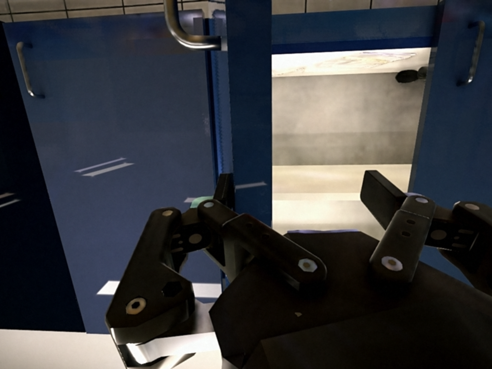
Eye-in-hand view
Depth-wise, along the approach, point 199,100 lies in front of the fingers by 398 mm.
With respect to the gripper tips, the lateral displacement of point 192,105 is 156 mm to the left.
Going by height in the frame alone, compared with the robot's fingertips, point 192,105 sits higher.
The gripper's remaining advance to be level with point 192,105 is 398 mm.
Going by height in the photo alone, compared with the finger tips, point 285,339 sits lower.
